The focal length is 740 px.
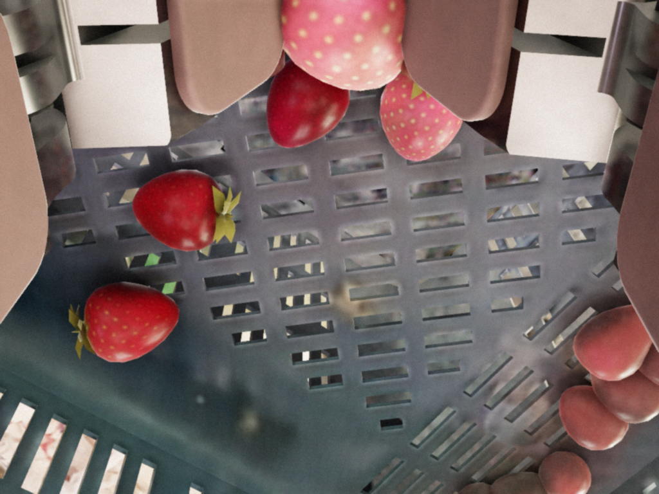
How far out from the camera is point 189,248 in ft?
0.88

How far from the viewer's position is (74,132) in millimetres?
105

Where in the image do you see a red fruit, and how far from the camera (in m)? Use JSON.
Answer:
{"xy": [613, 353], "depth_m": 0.297}

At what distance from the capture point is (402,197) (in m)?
0.29

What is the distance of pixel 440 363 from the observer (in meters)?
0.55

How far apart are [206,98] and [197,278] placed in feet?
0.66

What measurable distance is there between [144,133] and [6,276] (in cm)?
4.1

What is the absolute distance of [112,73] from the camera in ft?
0.33

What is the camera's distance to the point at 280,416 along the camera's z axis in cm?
33.9

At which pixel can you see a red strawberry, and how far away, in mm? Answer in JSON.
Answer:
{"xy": [143, 318], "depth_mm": 284}

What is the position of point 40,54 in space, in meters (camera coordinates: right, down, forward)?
(-0.037, -0.024, 0.094)

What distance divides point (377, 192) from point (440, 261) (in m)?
0.27

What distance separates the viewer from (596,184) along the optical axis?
0.941ft

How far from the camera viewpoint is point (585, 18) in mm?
95

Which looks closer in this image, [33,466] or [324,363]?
[324,363]

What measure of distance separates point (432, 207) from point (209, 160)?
8.9 centimetres

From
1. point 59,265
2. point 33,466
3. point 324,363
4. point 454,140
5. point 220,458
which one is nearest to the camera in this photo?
point 454,140

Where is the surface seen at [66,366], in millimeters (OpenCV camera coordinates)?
(-115, 52, 322)

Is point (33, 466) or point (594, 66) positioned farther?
point (33, 466)
